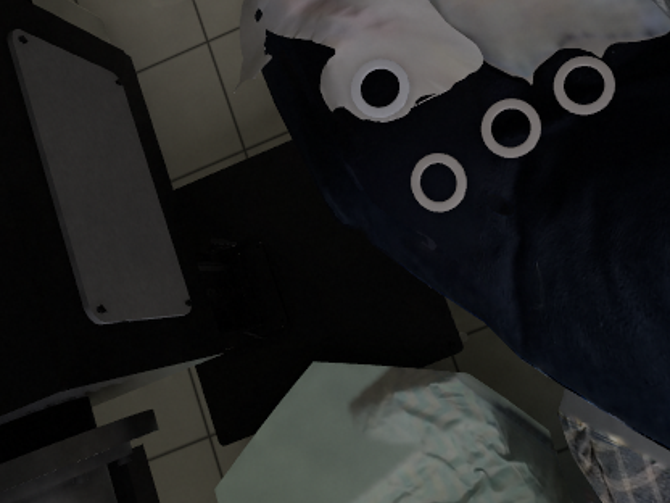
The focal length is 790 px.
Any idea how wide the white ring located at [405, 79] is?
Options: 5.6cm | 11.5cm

5.6cm

